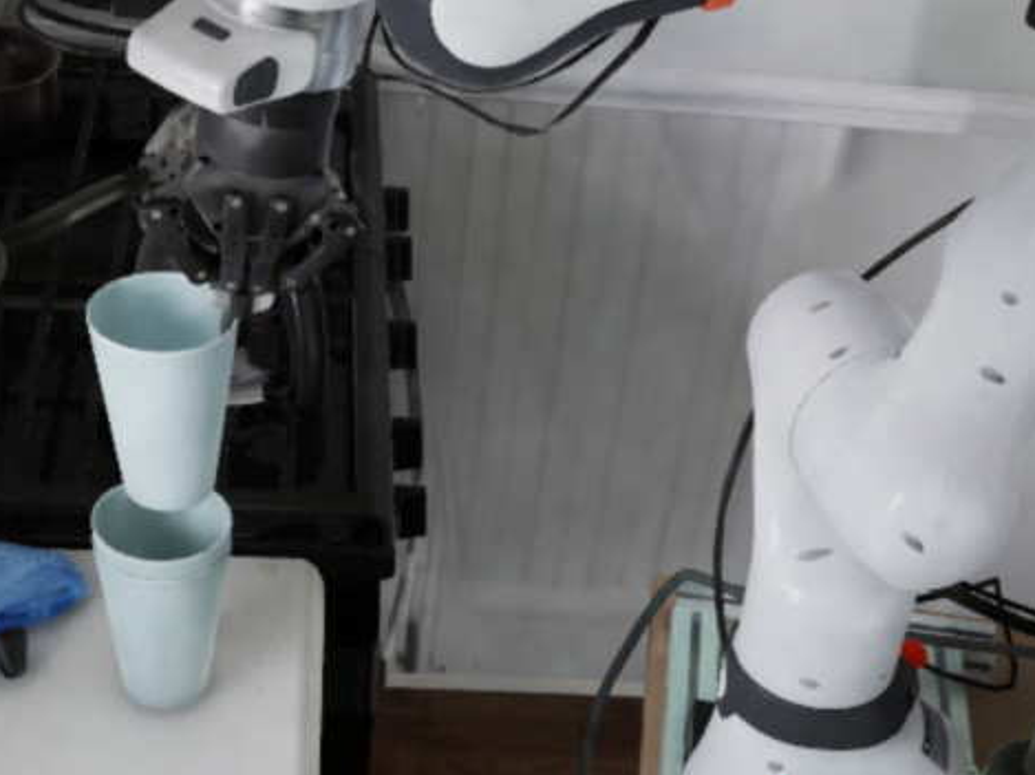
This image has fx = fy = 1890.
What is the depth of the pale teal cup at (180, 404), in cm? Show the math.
Physical size ≈ 14.4 cm
Endpoints: (151, 271), (202, 501)
Size in pixels = √((202 - 151)² + (501 - 271)²) = 236 px
Distance from the camera = focal length × physical size / size in pixels = 1890 × 14.4 / 236 = 115.3 cm
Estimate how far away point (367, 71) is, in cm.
119.4
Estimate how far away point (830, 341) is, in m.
1.160
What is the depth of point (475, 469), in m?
2.449
